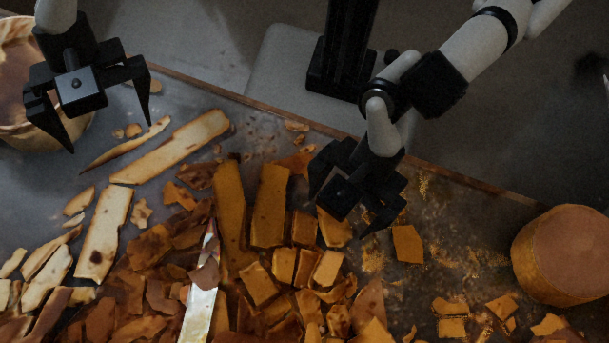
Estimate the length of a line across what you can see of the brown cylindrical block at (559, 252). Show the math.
Real span ≈ 14.2 cm
Edges: (559, 205), (559, 307)
Apparent span = 307 - 205 = 102 px
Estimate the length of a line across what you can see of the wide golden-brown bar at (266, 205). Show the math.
Real span ≈ 4.5 cm
Edges: (254, 204), (285, 207)
Apparent span = √((285 - 254)² + (207 - 204)²) = 31 px
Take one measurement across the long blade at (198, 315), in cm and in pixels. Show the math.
Real span ≈ 3.4 cm
Edges: (185, 312), (211, 318)
Apparent span = √((211 - 185)² + (318 - 312)²) = 27 px
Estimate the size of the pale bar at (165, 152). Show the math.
Real span ≈ 18.5 cm
Edges: (120, 183), (224, 114)
Apparent span = √((224 - 120)² + (183 - 114)²) = 125 px
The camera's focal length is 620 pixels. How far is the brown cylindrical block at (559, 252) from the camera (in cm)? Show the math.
Depth = focal length · real span / apparent span = 620 · 14.2 / 102 = 86.3 cm
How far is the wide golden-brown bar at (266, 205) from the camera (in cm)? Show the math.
Depth = focal length · real span / apparent span = 620 · 4.5 / 31 = 90.0 cm
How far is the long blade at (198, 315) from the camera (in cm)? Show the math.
Depth = focal length · real span / apparent span = 620 · 3.4 / 27 = 78.1 cm
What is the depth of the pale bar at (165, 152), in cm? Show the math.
Depth = focal length · real span / apparent span = 620 · 18.5 / 125 = 91.8 cm
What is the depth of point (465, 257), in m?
0.90
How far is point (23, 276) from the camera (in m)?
0.85
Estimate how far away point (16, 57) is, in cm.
87.8
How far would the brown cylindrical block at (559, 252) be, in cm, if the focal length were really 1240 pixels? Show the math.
Depth = focal length · real span / apparent span = 1240 · 14.2 / 102 = 172.6 cm
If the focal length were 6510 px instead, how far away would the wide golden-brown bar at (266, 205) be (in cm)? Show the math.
Depth = focal length · real span / apparent span = 6510 · 4.5 / 31 = 945.0 cm
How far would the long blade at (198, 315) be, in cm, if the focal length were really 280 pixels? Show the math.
Depth = focal length · real span / apparent span = 280 · 3.4 / 27 = 35.3 cm
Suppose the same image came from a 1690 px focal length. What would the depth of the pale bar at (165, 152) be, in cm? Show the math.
Depth = focal length · real span / apparent span = 1690 · 18.5 / 125 = 250.1 cm
